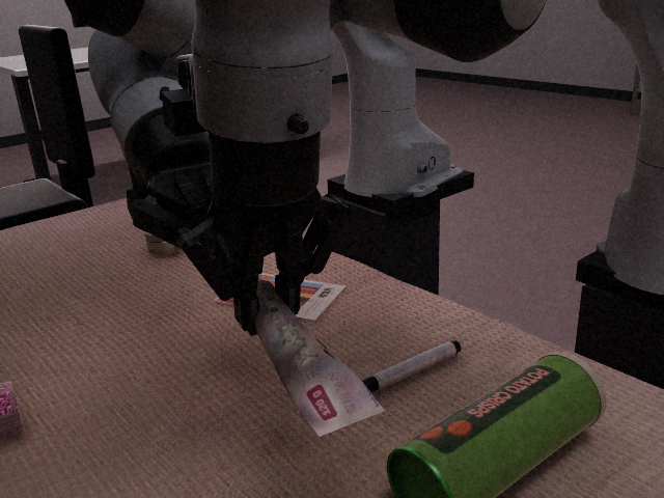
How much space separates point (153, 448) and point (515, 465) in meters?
0.306

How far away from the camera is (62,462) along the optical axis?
556mm

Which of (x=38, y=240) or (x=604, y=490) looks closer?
(x=604, y=490)

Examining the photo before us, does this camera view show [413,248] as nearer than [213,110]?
No

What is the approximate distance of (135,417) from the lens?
0.607 m

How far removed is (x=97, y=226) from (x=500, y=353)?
71.3 centimetres

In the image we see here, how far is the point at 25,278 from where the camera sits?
90.4 centimetres

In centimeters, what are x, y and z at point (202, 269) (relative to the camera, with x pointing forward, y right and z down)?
(44.8, -9.0, 1.4)

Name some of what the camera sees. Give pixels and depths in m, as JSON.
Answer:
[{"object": "toothpaste tube", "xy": [338, 391], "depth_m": 0.443}, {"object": "green can", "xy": [546, 402], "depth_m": 0.500}, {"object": "white marker pen", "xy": [430, 357], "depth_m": 0.648}]

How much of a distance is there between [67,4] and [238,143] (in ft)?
0.977

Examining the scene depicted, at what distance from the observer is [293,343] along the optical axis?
1.528ft

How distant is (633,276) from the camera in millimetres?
748

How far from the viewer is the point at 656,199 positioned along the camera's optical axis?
2.338 feet

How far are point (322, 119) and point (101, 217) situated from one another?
2.675 feet

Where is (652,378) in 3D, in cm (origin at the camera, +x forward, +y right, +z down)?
(76.4, 37.9, 15.3)

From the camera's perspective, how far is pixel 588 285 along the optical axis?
0.804 metres

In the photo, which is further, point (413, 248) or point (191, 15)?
point (413, 248)

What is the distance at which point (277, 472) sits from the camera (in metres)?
0.531
